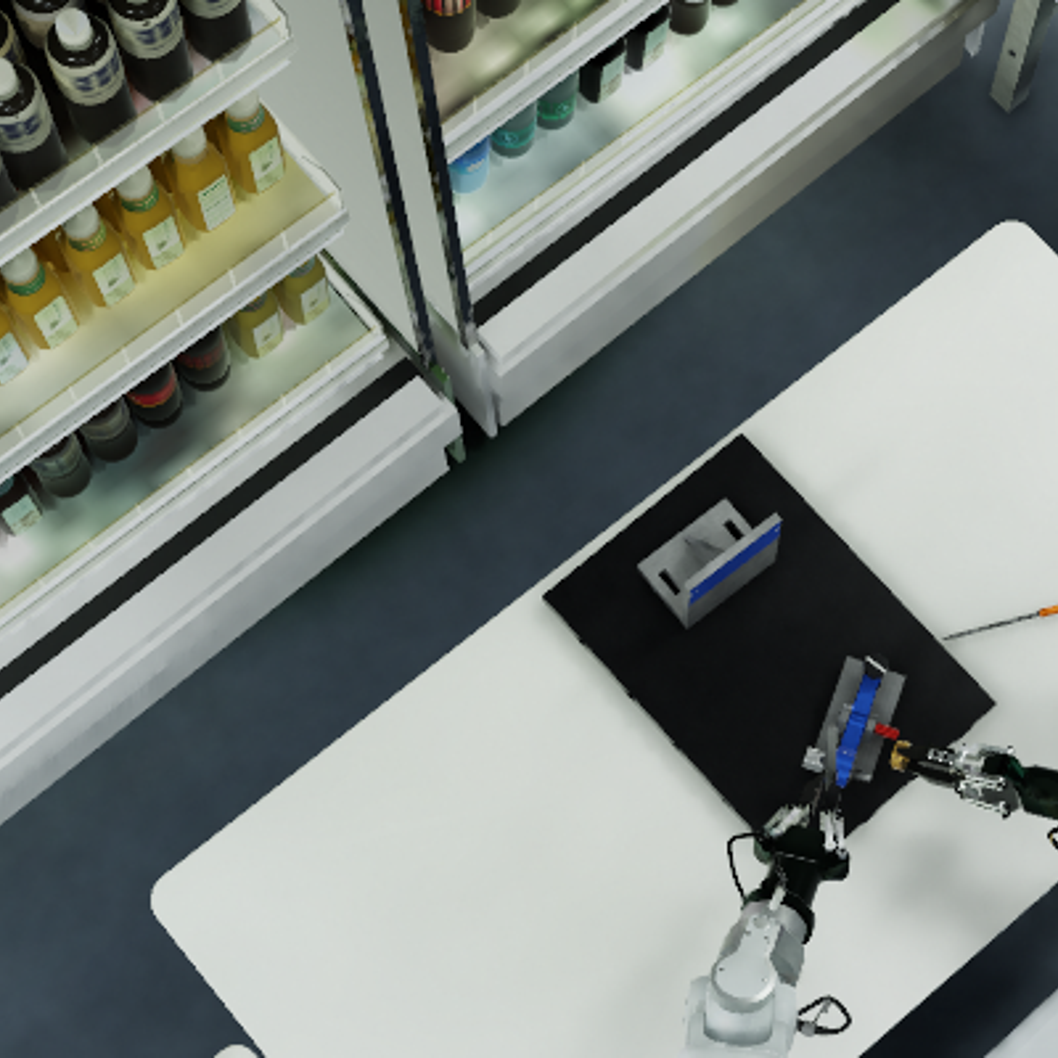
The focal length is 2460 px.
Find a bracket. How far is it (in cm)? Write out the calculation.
Pixel: (696, 572)
Edges: (693, 523), (742, 586)
Apparent size = √((742 - 693)² + (586 - 523)²) = 80 px
Physical size ≈ 8.8 cm
Depth = focal length × physical size / apparent size = 2460 × 8.8 / 80 = 270.6 cm
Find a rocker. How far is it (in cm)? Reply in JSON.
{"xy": [858, 720], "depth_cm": 249.8}
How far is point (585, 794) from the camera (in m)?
2.533
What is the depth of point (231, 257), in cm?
278.4
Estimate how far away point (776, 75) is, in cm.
330.8
